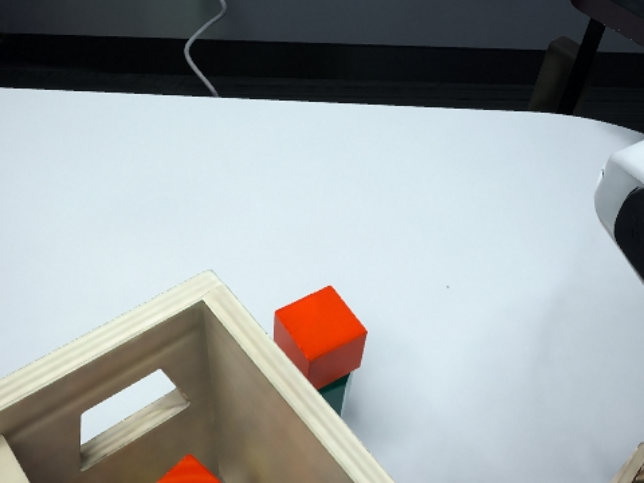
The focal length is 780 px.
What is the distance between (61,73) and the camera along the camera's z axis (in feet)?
5.760

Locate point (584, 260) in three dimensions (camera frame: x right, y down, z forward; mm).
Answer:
(150, 11, 446)

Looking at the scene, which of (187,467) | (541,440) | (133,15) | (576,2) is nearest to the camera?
(187,467)

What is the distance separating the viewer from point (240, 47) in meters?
1.723

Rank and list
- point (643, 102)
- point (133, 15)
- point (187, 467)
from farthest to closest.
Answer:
point (643, 102) > point (133, 15) > point (187, 467)

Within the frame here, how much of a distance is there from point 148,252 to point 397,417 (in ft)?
0.536

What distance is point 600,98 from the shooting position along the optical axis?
1.805 meters

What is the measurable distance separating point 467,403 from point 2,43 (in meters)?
1.604

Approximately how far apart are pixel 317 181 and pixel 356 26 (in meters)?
1.297

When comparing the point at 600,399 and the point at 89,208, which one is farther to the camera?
the point at 89,208

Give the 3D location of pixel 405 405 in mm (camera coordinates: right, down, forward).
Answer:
(41, 80, 378)

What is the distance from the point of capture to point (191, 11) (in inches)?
65.21

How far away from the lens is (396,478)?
1.161ft

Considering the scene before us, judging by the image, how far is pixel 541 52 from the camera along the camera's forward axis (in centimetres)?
175.6

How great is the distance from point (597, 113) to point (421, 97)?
0.401m

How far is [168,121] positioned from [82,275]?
13.0 cm

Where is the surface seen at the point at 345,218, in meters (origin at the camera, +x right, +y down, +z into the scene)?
(0.014, -0.014, 0.457)

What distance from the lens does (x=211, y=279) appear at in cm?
24.4

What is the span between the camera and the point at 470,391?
38.6 centimetres

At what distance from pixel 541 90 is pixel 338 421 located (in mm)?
490

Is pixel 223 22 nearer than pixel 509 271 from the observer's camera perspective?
No

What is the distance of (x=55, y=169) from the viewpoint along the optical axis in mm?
468

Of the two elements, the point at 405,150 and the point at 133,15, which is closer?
the point at 405,150
